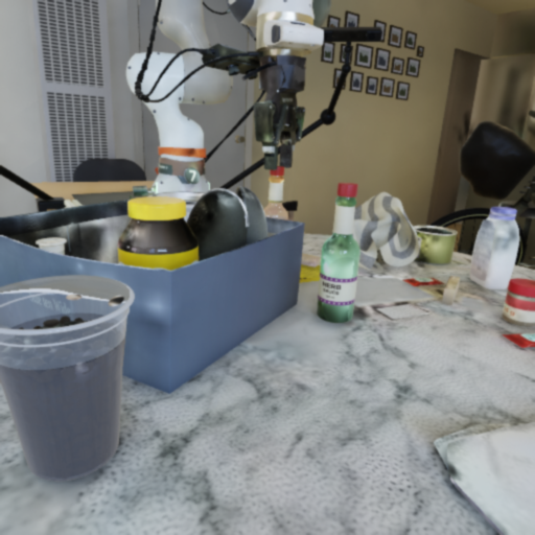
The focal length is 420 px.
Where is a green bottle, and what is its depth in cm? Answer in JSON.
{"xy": [331, 274], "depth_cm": 52.4}
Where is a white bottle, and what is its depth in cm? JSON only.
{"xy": [498, 270], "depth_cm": 68.2}
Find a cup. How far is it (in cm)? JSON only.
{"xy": [55, 431], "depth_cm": 26.3}
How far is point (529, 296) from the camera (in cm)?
54.7
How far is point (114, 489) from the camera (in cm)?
27.8
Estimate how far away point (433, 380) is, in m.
0.424
